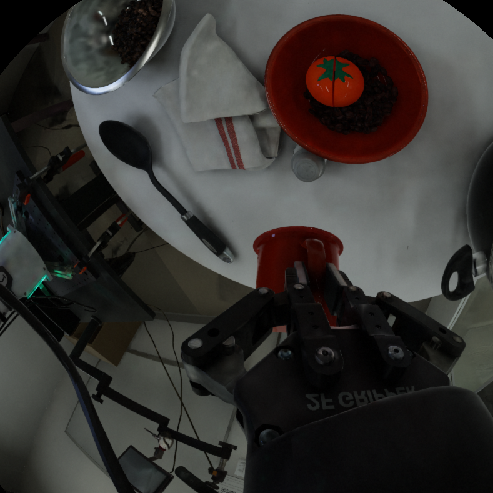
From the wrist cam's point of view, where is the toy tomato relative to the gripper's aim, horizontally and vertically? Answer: right 2.8 cm, up 16.0 cm
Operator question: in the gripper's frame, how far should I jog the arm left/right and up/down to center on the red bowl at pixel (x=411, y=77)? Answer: right 10.9 cm, up 19.2 cm
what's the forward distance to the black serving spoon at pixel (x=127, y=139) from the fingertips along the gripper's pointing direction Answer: 19.3 cm
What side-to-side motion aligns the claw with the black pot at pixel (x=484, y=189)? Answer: right 22.4 cm
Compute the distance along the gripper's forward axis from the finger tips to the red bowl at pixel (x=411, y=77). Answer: 6.0 cm
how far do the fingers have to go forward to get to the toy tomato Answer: 6.6 cm
